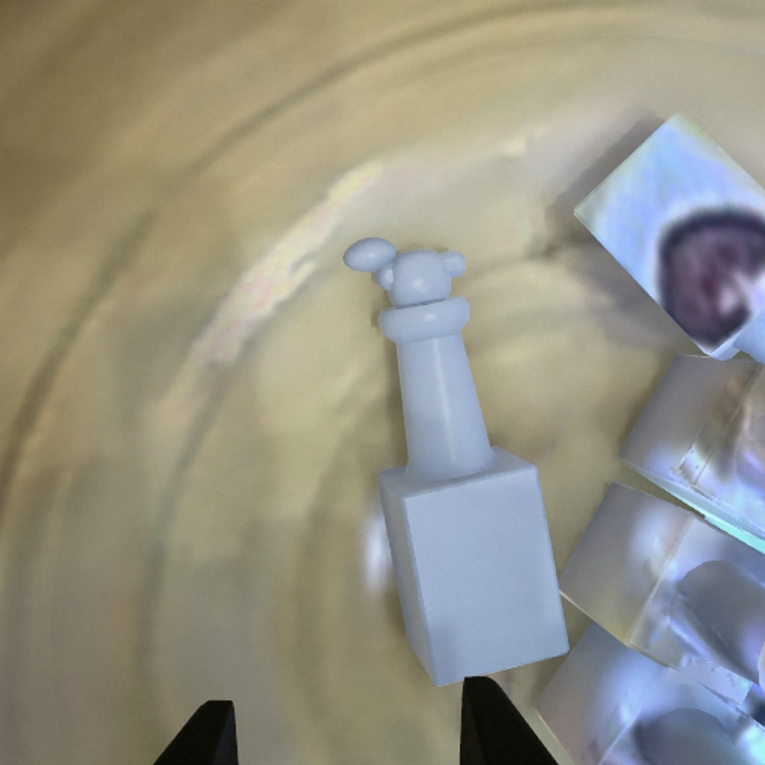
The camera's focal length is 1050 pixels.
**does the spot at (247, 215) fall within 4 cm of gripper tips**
No.

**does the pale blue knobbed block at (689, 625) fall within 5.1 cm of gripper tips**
No.

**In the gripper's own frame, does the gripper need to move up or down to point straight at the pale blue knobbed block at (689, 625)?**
Down.

